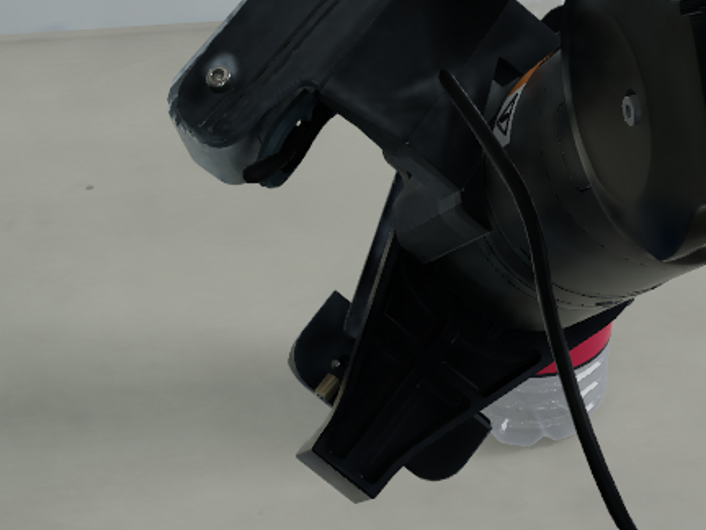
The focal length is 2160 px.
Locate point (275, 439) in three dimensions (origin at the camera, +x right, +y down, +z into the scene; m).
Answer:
(-0.029, 0.066, 0.818)

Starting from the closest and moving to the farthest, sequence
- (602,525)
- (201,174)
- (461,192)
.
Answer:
(461,192) → (602,525) → (201,174)

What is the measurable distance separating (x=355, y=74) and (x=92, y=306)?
1.317ft

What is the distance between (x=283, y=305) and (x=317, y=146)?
0.372 ft

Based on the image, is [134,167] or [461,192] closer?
[461,192]

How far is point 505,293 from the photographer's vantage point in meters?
0.52

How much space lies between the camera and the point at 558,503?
78.9 centimetres

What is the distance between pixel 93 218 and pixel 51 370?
10.0 centimetres

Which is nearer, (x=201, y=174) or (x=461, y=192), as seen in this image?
(x=461, y=192)

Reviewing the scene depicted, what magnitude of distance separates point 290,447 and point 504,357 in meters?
0.28

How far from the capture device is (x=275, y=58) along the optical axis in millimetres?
502

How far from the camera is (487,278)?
51.8 cm

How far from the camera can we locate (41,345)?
33.98 inches

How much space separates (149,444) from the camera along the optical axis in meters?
0.82

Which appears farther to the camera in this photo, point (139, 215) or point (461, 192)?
point (139, 215)

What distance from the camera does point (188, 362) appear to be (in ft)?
2.80

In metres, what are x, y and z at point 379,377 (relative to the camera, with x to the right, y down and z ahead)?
(0.007, 0.028, 0.538)

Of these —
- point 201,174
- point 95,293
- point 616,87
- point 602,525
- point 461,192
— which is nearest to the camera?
point 616,87

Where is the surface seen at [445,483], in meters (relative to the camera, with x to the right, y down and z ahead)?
(0.034, 0.080, 0.798)

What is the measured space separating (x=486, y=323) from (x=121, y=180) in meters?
0.43

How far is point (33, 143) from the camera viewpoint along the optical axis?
0.98m

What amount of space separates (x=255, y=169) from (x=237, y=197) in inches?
17.53

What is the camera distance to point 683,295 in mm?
883
